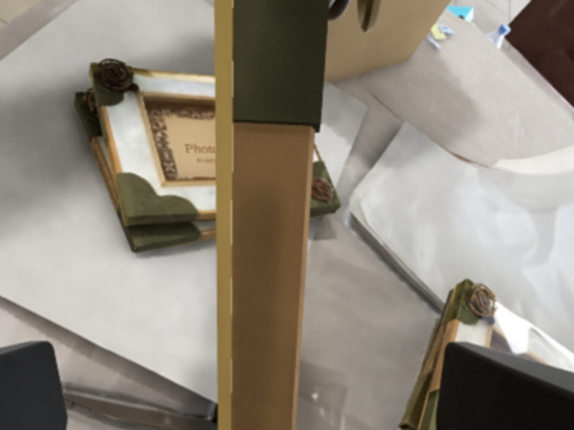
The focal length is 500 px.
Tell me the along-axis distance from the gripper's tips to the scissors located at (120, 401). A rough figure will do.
27cm in the pointing direction.

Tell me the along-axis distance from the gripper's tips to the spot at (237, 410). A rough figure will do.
2cm in the pointing direction.

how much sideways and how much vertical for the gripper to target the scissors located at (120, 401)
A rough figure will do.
13cm left and 20cm down, then it's aligned.

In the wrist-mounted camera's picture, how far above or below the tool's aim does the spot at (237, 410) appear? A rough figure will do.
Target offset 2cm down.

